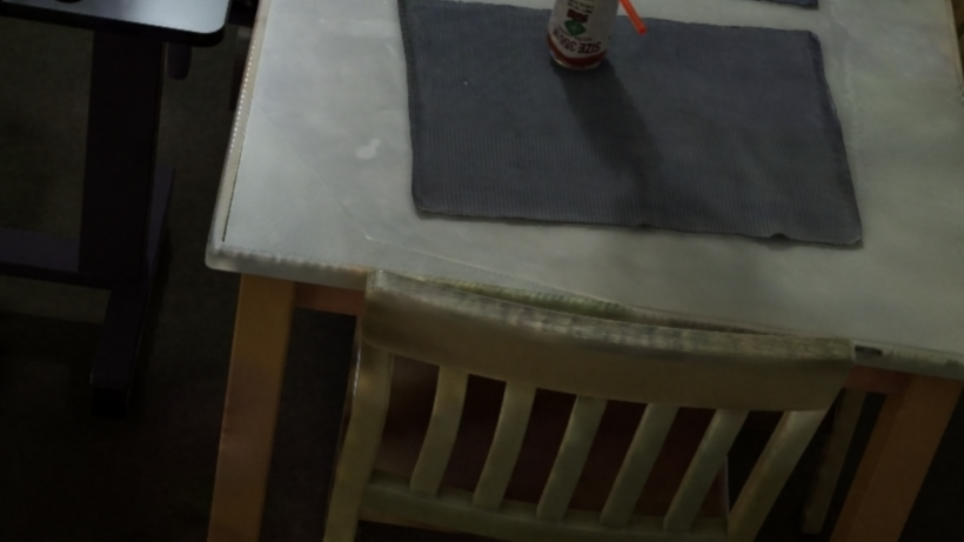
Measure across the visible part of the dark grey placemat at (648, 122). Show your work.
Real span ≈ 44.7 cm
Edges: (408, 104), (842, 137)
Span in pixels = √((842 − 408)² + (137 − 104)²) = 435 px
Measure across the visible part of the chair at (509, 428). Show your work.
Real span ≈ 41.0 cm
Edges: (344, 404), (792, 470)
Span in pixels = √((792 − 344)² + (470 − 404)²) = 453 px
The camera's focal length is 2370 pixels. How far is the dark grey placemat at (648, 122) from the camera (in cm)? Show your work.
Depth = focal length × real span ÷ span in pixels = 2370 × 44.7 ÷ 435 = 243.5 cm
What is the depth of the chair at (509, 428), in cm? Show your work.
Depth = focal length × real span ÷ span in pixels = 2370 × 41.0 ÷ 453 = 214.5 cm
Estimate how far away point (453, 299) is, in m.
1.952
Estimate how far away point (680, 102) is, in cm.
241.7
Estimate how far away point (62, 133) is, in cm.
333.4
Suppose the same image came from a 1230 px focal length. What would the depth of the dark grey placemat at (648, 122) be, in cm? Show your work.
Depth = focal length × real span ÷ span in pixels = 1230 × 44.7 ÷ 435 = 126.4 cm
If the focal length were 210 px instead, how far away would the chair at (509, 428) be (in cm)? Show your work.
Depth = focal length × real span ÷ span in pixels = 210 × 41.0 ÷ 453 = 19.0 cm
